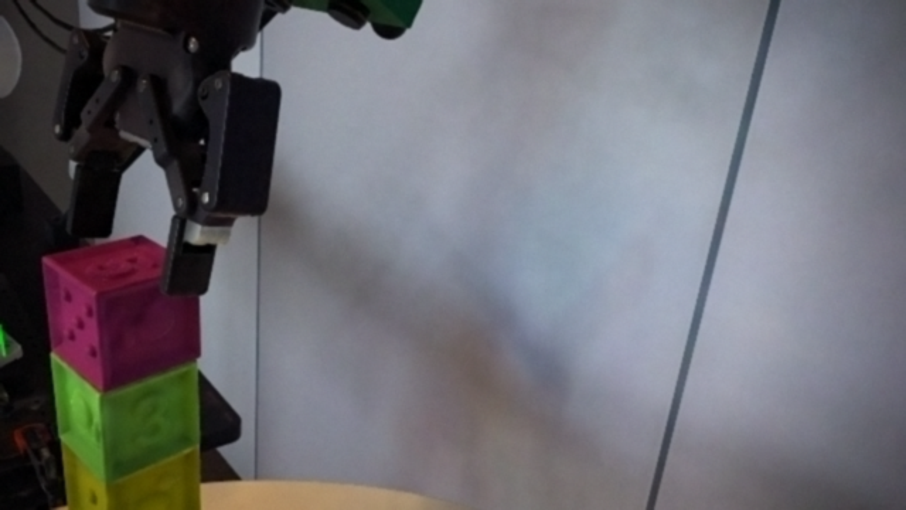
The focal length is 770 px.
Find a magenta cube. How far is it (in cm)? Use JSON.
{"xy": [94, 291], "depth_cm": 35.0}
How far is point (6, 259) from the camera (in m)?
1.201
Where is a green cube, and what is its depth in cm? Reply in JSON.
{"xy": [142, 427], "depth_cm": 39.8}
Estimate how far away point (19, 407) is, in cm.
83.8
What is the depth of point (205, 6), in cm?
32.9
